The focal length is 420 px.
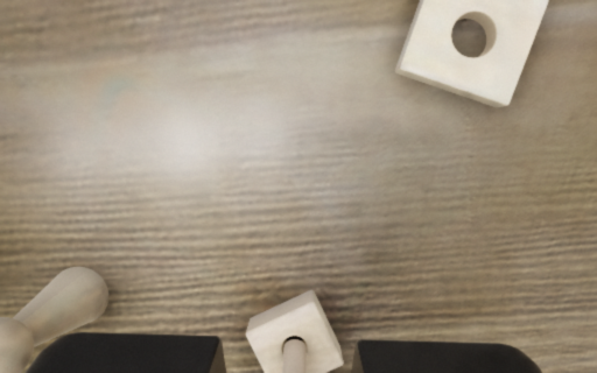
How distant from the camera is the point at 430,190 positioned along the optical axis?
0.177 m

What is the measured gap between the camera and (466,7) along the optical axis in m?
0.161

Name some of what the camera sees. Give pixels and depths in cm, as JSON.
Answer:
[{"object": "thin wooden pole", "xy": [297, 346], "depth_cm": 16.3}, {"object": "larger wooden block", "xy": [494, 65], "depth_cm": 16.3}]

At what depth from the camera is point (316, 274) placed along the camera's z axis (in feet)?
0.591

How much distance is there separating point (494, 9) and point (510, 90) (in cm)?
3.1

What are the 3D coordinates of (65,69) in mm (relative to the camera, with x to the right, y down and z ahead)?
(-95, -48, 173)

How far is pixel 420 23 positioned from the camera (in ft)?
0.531

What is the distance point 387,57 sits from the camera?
0.565 ft

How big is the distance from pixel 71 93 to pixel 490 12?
0.553ft

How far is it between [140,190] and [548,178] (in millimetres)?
170

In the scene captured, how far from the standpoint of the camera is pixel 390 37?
0.172 meters

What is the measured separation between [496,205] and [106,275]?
0.547ft

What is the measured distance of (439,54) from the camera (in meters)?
0.163

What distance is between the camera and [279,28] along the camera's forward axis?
171mm

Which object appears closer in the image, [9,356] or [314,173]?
[9,356]

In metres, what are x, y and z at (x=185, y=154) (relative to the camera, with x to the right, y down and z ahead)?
(-0.047, -0.013, 0.176)

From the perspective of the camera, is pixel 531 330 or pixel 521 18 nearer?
pixel 521 18

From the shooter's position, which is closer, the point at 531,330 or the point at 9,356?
the point at 9,356
